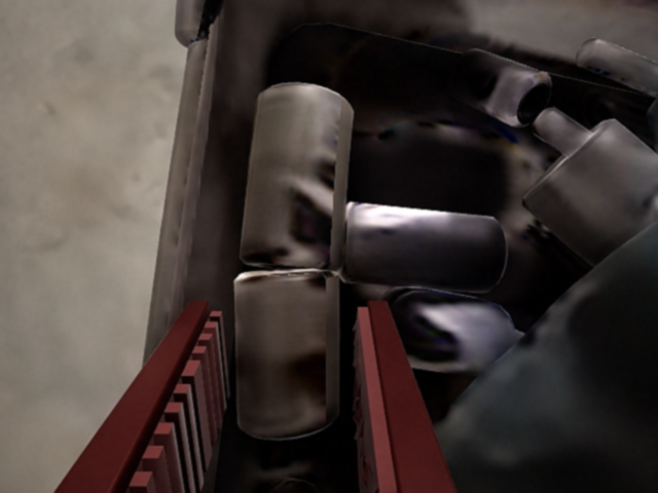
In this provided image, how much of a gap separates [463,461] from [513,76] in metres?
0.082

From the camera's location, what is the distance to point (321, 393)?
0.092 m

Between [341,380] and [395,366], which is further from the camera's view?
[341,380]

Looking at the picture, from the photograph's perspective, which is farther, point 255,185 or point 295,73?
point 295,73

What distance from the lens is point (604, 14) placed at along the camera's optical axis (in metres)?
0.125

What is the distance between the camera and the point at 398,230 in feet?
0.310

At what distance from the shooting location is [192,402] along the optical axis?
0.240ft

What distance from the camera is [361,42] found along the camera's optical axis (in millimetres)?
118

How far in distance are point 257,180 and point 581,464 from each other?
80 millimetres

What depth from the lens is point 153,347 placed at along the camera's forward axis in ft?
0.274

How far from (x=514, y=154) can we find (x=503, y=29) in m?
0.035

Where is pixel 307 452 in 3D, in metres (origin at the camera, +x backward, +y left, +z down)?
(-0.112, 0.005, 0.050)

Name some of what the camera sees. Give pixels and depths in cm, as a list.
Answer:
- socket [272, 321]: 8.8 cm

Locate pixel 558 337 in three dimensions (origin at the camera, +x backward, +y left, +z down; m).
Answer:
(-0.091, -0.045, 0.018)

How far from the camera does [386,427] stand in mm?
60

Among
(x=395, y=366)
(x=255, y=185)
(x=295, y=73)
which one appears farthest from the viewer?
(x=295, y=73)

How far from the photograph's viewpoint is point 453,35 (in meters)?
0.128

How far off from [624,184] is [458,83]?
0.044 metres
